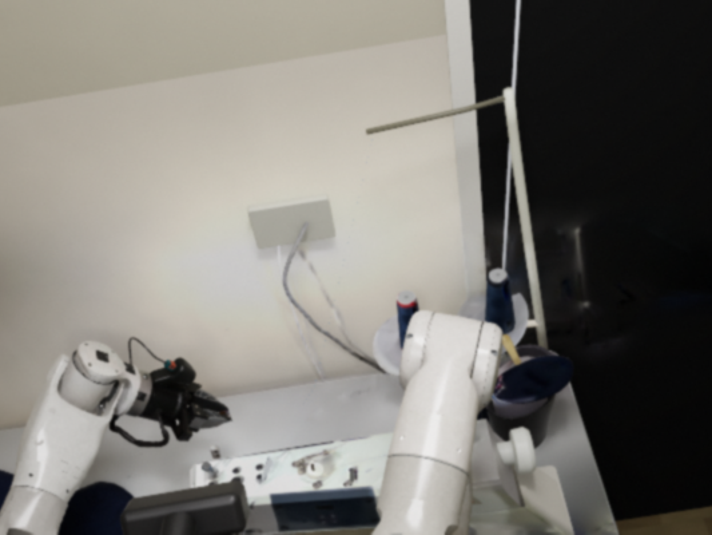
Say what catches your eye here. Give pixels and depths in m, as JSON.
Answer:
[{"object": "white round knob", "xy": [518, 452], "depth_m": 1.480}, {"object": "dark blue tapered cylinder", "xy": [505, 313], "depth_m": 1.697}]

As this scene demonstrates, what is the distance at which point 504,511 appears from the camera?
4.884ft

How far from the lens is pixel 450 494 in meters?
1.06

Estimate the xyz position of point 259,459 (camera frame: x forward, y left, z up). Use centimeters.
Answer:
(149.9, 14.6, -29.1)

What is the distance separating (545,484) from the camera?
1.61m

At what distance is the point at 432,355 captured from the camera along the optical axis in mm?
1125

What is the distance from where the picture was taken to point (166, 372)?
1.55 metres

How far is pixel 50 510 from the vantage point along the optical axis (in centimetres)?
136.7

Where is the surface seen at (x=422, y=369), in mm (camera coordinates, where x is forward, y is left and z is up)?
(1122, -76, -116)

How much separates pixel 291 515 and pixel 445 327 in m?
0.49

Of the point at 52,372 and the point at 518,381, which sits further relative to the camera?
the point at 518,381

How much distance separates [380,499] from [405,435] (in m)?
0.07

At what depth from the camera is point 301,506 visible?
1.46 m

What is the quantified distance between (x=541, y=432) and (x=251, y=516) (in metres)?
0.52

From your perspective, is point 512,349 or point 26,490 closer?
point 26,490

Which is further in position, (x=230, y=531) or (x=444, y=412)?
(x=444, y=412)

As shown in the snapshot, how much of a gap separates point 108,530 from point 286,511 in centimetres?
40.0

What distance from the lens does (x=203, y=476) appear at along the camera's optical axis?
1.49 m
